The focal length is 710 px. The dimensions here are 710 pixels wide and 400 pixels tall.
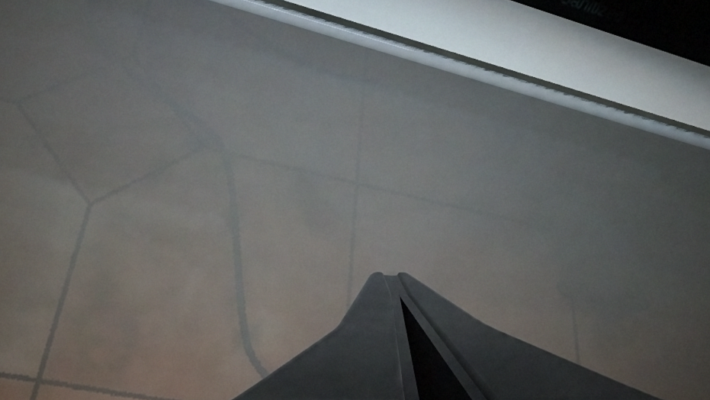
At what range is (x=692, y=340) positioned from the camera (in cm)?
26.6

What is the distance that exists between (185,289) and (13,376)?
0.19m

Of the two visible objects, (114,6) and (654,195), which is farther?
(654,195)

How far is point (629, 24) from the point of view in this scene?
0.477ft

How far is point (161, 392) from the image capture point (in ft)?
1.28

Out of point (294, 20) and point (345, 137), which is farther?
point (345, 137)

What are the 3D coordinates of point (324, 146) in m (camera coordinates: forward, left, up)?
(0.175, 0.007, 0.013)

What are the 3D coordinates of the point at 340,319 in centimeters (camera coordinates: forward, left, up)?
(27.4, 0.6, -4.6)

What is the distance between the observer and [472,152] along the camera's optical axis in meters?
0.17

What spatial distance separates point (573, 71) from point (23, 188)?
0.15m

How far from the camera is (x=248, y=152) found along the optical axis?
0.18 metres

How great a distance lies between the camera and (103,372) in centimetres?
36.3

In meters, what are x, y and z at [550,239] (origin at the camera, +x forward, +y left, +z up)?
(0.207, -0.056, -0.011)

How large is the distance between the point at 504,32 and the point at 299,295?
5.51 inches

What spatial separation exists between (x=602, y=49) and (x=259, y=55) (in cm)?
7.1

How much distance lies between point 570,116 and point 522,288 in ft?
0.31

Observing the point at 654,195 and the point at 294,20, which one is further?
the point at 654,195

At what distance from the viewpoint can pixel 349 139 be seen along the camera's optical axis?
0.17 meters

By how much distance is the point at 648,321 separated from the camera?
0.25 metres

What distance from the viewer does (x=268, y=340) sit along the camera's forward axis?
0.30 metres

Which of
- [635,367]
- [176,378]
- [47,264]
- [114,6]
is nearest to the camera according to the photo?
[114,6]

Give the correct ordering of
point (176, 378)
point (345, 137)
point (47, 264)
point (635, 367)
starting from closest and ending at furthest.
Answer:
point (345, 137) → point (47, 264) → point (635, 367) → point (176, 378)

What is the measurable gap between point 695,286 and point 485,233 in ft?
0.24
